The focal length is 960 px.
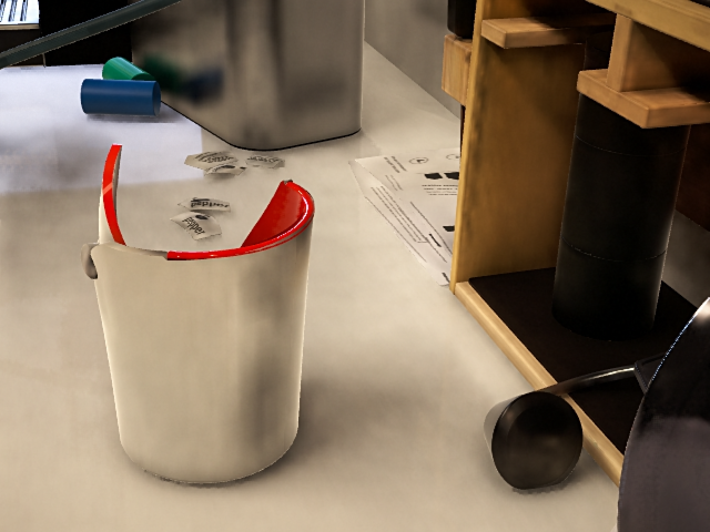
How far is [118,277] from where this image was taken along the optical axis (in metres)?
0.354

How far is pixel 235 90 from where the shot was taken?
0.726 metres

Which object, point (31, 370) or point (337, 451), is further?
point (31, 370)

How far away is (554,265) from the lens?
55.5cm

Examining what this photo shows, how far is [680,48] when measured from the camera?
36.7cm

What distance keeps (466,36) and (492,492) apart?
0.241 m

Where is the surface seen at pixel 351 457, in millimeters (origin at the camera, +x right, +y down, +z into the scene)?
(-2, 82, 414)

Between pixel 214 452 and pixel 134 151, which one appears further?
pixel 134 151

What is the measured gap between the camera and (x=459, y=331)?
0.509 m

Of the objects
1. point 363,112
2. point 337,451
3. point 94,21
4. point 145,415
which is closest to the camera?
point 145,415

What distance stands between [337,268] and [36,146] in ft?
0.997

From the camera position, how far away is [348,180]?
69.6cm

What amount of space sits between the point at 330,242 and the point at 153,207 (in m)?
0.128

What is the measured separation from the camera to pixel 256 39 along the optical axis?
0.703 meters

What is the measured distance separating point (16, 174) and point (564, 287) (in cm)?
40.9

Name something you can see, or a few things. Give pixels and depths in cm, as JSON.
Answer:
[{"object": "blue cylinder", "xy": [140, 98], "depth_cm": 79.2}, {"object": "power cord", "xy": [127, 12], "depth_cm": 55.1}, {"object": "pepper packet", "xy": [203, 226], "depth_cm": 60.9}]

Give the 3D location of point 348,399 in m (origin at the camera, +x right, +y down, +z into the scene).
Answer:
(-0.003, 0.063, 0.452)

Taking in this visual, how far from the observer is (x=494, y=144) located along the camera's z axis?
50.8 cm
